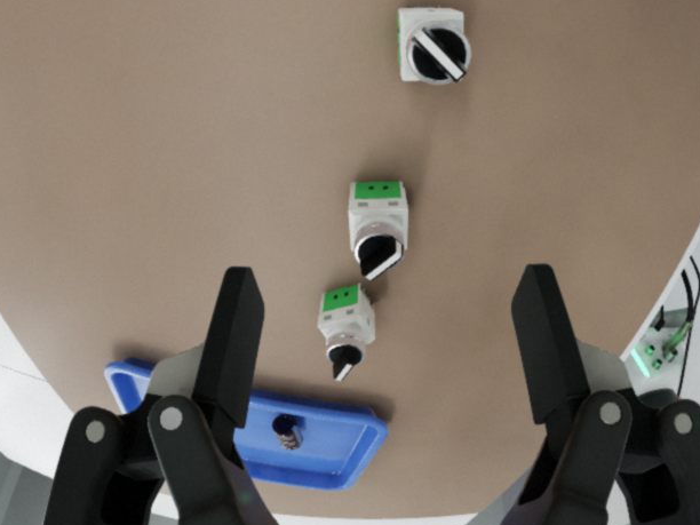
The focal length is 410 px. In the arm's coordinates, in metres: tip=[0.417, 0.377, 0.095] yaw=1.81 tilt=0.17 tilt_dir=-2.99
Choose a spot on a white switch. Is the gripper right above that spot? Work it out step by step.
White switch: at (384, 248)
Spot straight below the gripper: (378, 102)
Error right in the picture ≈ 0.002 m
Error up in the picture ≈ -0.060 m
Picture right, in the arm's axes = (cos(yaw), sin(yaw)) = (cos(1.81), sin(1.81)) = (-0.237, 0.972)
Picture up, in the arm's axes = (-sin(yaw), cos(yaw)) = (-0.972, -0.237)
Move = error right · picture right + error up · picture up = 0.002 · (-0.237, 0.972) + (-0.060) · (-0.972, -0.237) = (0.058, 0.016) m
Target = tip + move = (0.417, 0.377) + (0.058, 0.016) = (0.475, 0.393) m
Distance to move = √(0.058² + 0.016²) = 0.060 m
Lined up (within 0.02 m)? 0.060 ≥ 0.02, so no
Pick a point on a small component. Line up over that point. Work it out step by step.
Small component: at (292, 437)
Spot straight below the gripper: (378, 102)
Error right in the picture ≈ -0.101 m
Error up in the picture ≈ -0.368 m
Picture right, in the arm's axes = (cos(yaw), sin(yaw)) = (cos(1.81), sin(1.81)) = (-0.237, 0.972)
Picture up, in the arm's axes = (-sin(yaw), cos(yaw)) = (-0.972, -0.237)
Move = error right · picture right + error up · picture up = -0.101 · (-0.237, 0.972) + (-0.368) · (-0.972, -0.237) = (0.382, -0.011) m
Target = tip + move = (0.417, 0.377) + (0.382, -0.011) = (0.799, 0.366) m
Distance to move = √(0.382² + (-0.011)²) = 0.382 m
Lined up already (within 0.02 m)? 0.382 ≥ 0.02, so no
